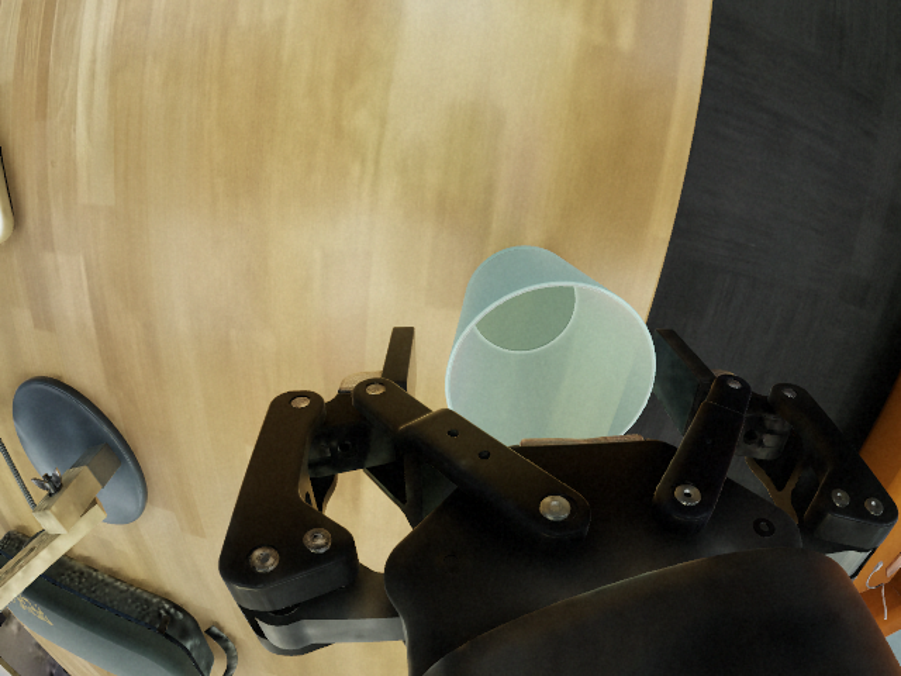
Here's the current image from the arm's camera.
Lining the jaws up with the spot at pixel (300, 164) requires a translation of ten centimetres left and six centimetres up.
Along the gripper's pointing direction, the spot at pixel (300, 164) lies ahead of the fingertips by six centimetres.
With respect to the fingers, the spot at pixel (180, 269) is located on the left.
